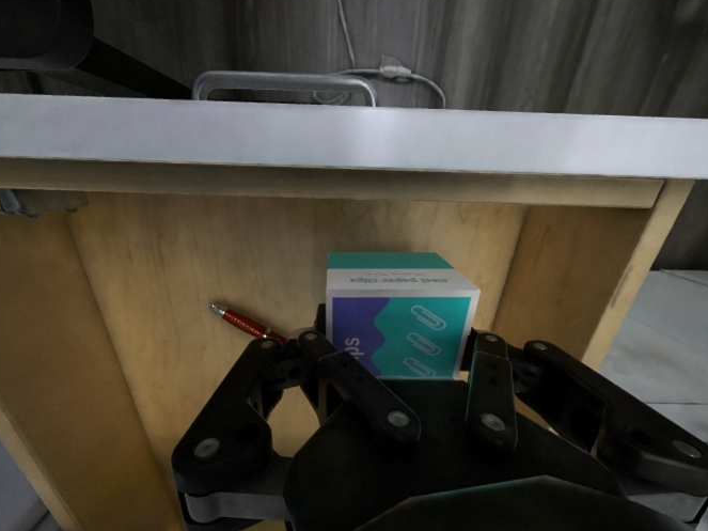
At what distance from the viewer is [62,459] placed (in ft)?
0.60

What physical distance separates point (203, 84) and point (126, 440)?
0.33m

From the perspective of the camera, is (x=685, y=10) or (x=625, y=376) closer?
(x=625, y=376)

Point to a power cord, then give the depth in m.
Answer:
(389, 63), 0.751 m

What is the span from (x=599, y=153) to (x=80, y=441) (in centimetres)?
37.9

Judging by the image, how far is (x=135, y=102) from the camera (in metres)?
0.08

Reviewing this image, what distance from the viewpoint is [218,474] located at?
0.06m

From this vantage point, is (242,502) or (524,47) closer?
(242,502)

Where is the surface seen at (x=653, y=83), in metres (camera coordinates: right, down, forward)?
(0.878, -0.531, 0.837)

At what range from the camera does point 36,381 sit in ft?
0.55

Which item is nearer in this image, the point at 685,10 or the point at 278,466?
the point at 278,466

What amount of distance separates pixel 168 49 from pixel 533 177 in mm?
1026

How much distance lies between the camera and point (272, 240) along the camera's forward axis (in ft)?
0.67

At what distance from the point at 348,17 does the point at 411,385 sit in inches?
37.80

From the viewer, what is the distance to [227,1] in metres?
0.70

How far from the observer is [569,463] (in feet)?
0.22

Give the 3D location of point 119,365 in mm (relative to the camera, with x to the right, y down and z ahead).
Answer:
(-230, 99, 236)

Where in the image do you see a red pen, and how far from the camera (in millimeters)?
(225, 314), 212 millimeters

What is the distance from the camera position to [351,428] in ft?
0.23
